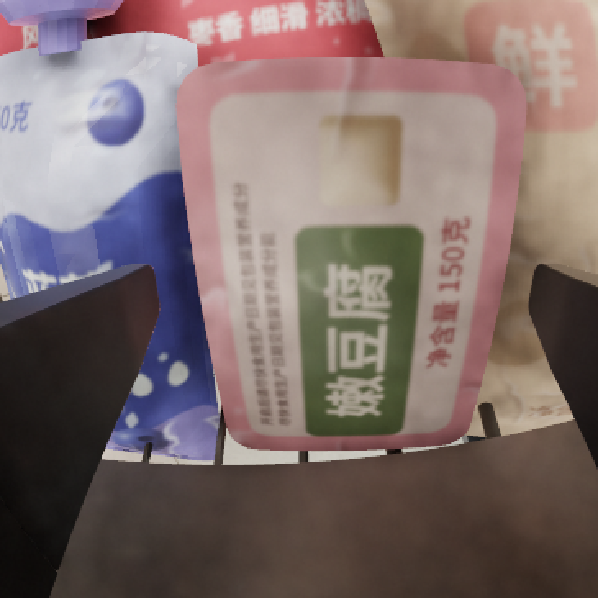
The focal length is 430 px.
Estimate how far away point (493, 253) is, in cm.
8.0
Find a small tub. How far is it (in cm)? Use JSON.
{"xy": [415, 159], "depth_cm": 7.3}
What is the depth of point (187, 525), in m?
0.087
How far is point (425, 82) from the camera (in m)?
0.067
